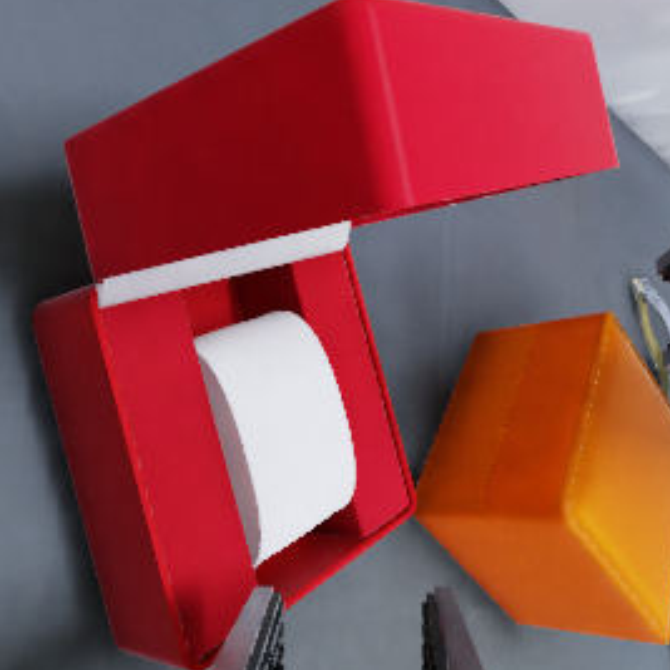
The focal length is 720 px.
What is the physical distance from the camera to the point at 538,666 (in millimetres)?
367

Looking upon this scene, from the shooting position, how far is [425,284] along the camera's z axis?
344 mm

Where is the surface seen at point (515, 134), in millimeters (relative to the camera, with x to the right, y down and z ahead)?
(37, -42, 142)

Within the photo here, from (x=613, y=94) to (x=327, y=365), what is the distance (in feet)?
1.341

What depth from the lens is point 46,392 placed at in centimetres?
21.5

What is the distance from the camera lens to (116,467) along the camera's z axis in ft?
0.643

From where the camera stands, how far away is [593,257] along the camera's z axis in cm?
47.9

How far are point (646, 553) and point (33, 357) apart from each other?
0.241 meters

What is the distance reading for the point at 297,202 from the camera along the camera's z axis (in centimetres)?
12.8

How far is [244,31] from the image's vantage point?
282 millimetres

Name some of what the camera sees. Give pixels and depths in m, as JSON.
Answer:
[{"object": "orange box", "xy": [538, 410], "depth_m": 0.301}, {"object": "red watch box", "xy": [299, 101], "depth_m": 0.122}, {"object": "white watch cushion", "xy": [299, 395], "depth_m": 0.223}]

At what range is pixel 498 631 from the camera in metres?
0.349

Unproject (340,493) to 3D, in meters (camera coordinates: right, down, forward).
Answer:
(0.003, 0.047, 0.236)
